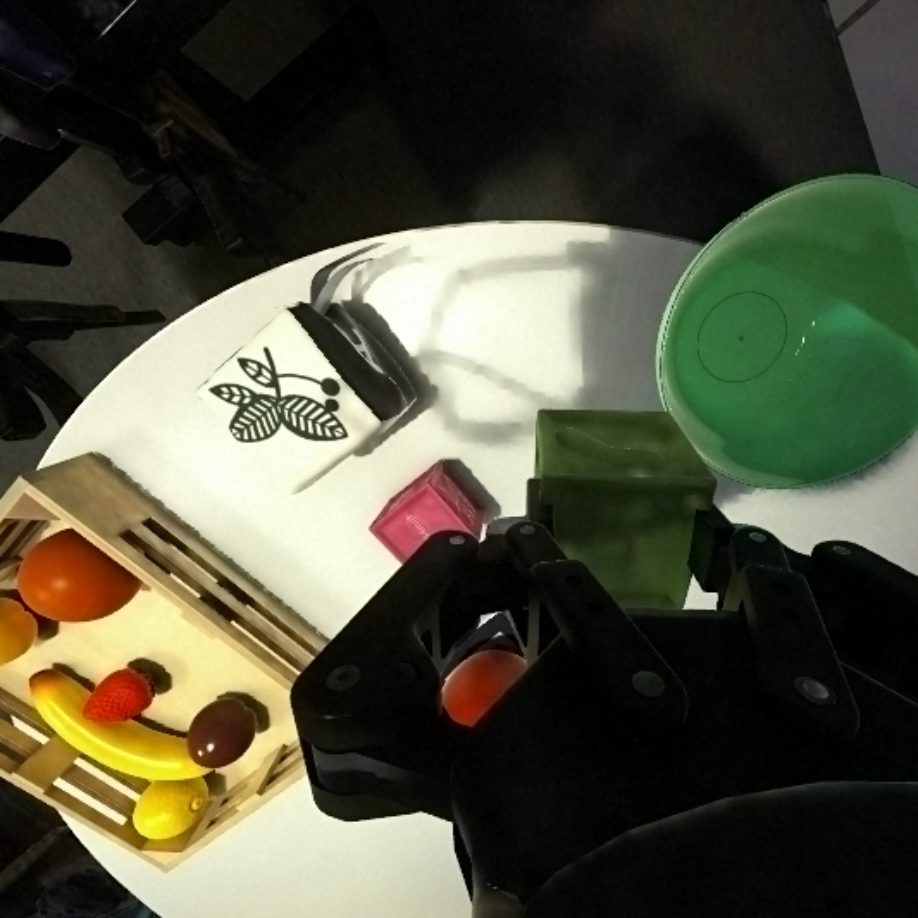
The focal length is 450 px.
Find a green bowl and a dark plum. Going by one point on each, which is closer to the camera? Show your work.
Green bowl: at (862, 290), depth ~ 26.6 cm
Dark plum: at (224, 739), depth ~ 38.7 cm
Compare the depths: 26.6 < 38.7
Closer: green bowl
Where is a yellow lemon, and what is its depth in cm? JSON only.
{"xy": [186, 800], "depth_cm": 42.3}
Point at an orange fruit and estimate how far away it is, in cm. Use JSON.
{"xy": [55, 569], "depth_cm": 30.5}
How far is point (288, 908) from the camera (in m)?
0.545
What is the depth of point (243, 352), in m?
0.240
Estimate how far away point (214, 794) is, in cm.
47.0
